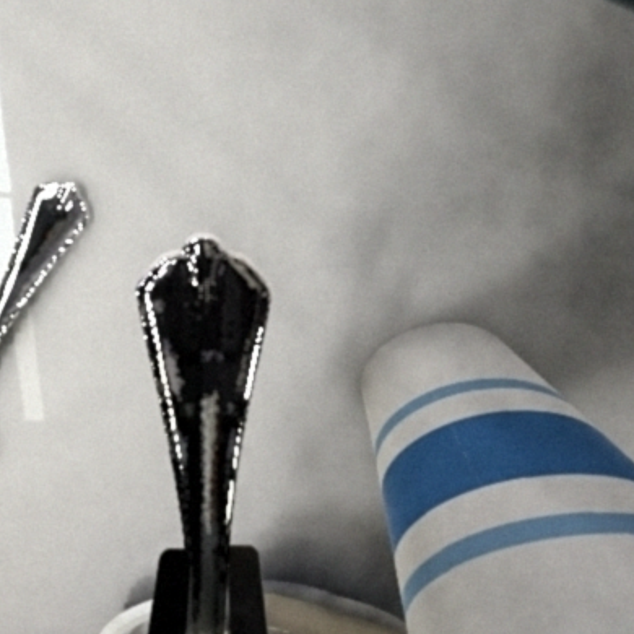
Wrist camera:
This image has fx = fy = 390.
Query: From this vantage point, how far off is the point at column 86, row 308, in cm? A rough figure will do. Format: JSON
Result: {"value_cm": 14}
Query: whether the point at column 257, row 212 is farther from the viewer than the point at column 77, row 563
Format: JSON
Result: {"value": false}
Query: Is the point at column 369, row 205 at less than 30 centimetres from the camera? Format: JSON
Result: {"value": true}
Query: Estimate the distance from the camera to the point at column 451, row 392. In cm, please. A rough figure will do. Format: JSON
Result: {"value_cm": 14}
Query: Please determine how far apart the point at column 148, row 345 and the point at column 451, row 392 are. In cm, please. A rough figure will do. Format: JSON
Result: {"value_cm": 11}
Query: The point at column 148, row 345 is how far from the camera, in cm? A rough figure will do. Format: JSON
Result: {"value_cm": 6}
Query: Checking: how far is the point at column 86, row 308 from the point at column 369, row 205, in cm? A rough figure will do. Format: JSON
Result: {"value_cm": 11}
